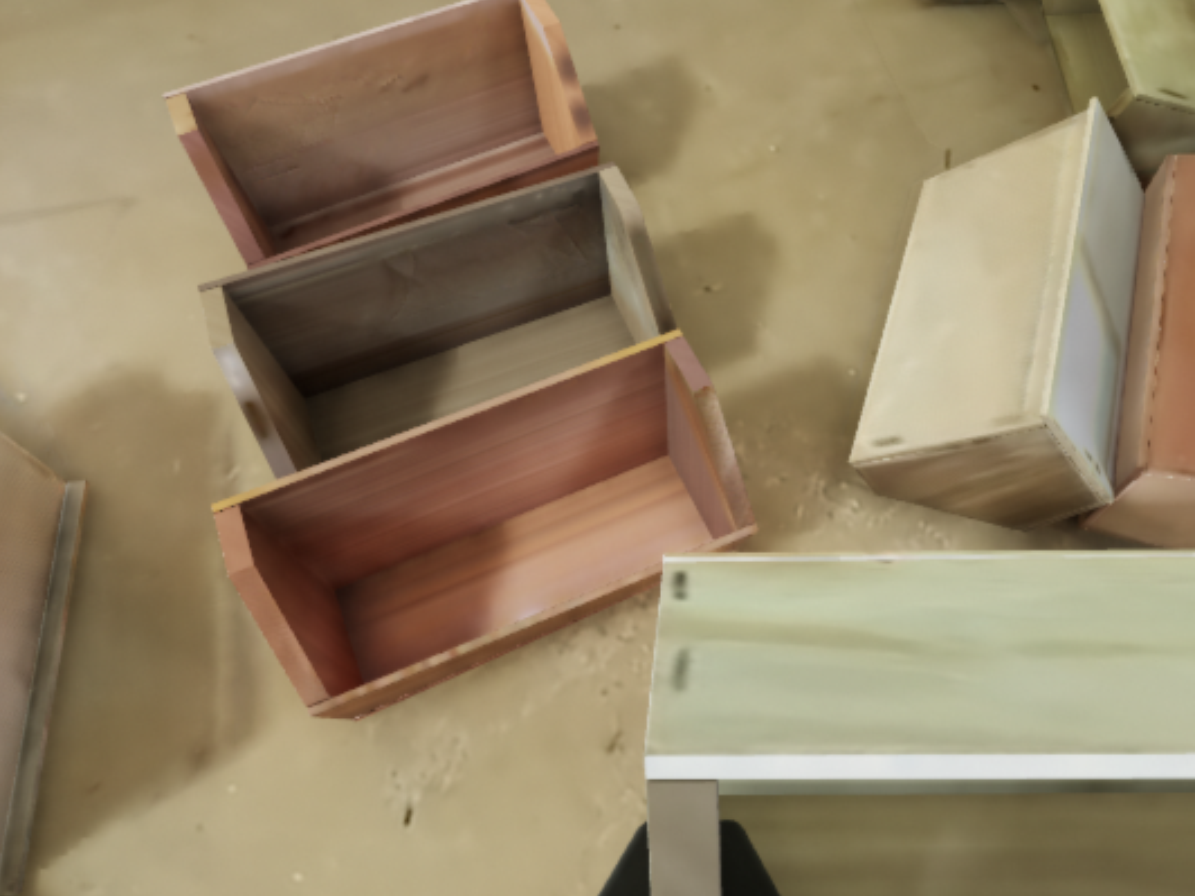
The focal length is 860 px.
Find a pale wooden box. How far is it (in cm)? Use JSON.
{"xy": [1009, 337], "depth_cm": 24.2}
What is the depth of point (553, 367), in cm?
29.2
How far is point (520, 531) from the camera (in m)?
0.27
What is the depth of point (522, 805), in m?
0.23
